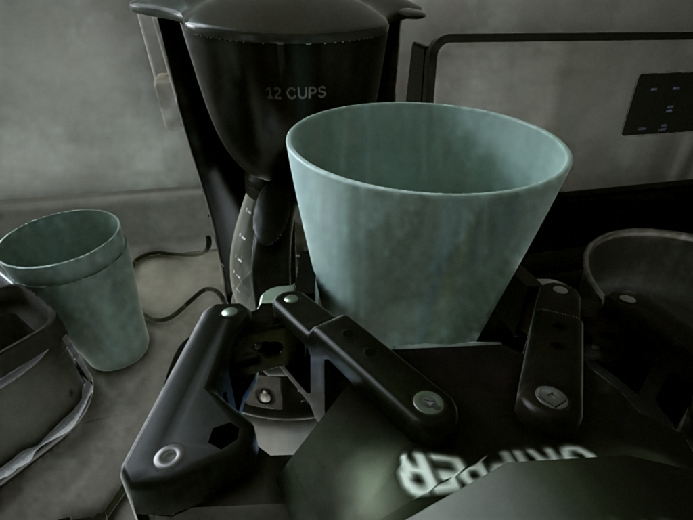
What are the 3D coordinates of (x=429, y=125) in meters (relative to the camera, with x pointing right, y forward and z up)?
(0.035, 0.160, 0.057)

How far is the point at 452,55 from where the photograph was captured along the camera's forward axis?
0.362 m

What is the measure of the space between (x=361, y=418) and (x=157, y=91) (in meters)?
0.454

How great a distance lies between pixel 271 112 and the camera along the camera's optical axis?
0.731 ft

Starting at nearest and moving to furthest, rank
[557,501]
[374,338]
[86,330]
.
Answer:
[557,501] < [374,338] < [86,330]

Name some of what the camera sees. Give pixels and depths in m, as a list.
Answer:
- cup [446,246]: 0.096 m
- unplugged power cable [225,302]: 0.369 m

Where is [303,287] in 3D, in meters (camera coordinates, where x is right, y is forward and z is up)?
(-0.015, 0.129, -0.009)

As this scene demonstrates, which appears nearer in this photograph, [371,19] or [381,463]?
[381,463]

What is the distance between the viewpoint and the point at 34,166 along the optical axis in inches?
18.30

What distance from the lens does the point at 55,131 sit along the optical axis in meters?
0.447

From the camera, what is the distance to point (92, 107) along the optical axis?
44.1 centimetres

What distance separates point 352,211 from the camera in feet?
0.317

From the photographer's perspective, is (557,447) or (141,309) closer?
(557,447)

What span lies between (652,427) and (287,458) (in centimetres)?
7.6

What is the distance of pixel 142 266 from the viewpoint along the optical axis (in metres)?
0.512

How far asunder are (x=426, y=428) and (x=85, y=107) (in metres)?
0.534

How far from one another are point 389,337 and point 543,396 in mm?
57

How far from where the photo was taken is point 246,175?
0.307m
